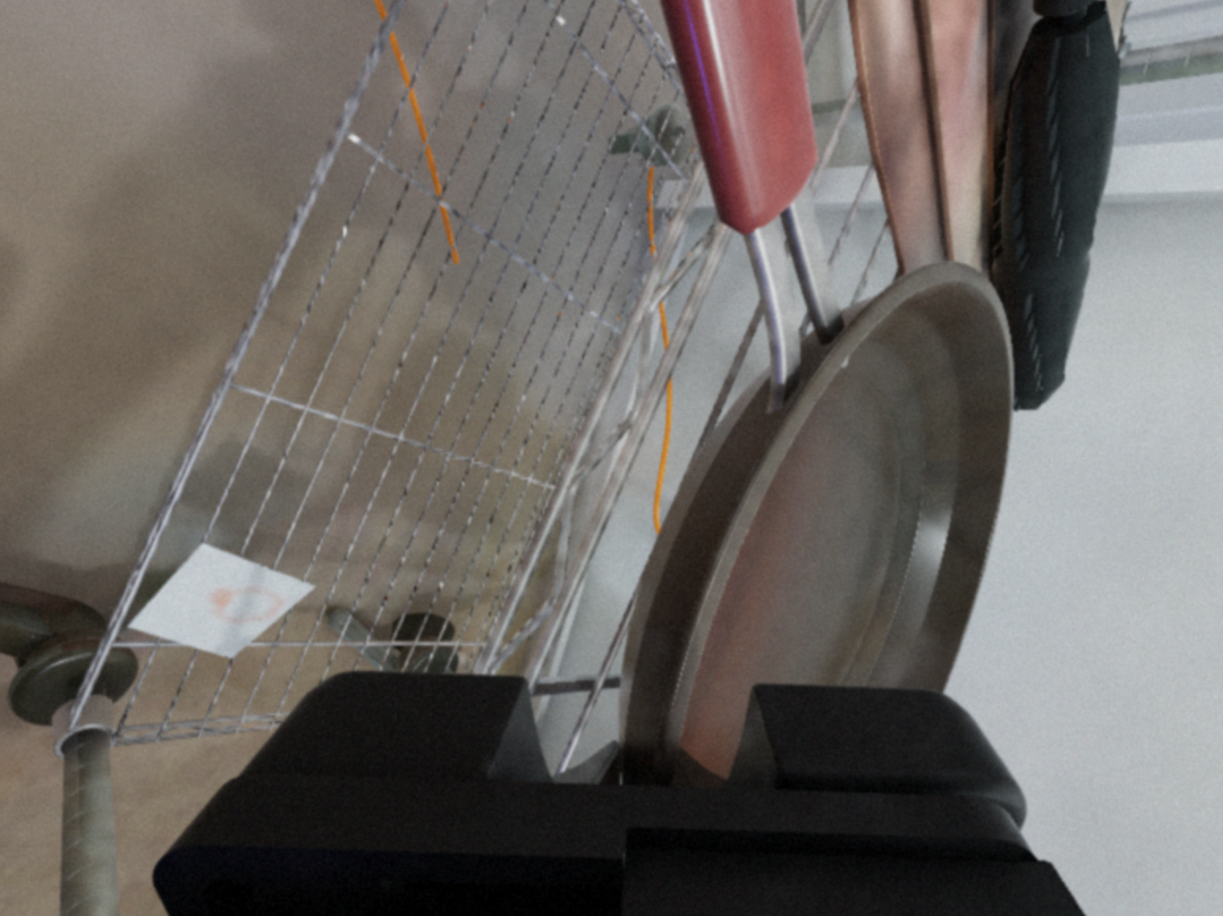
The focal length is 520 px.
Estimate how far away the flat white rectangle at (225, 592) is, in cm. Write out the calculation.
Actual size ≈ 9.2 cm
Edge pixels: (204, 649), (240, 556)
Apparent size = √((240 - 204)² + (649 - 556)²) = 100 px
Depth = focal length × actual size / apparent size = 520 × 9.2 / 100 = 47.8 cm
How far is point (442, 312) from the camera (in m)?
0.774
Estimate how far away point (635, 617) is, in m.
0.135
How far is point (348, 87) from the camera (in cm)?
61.8
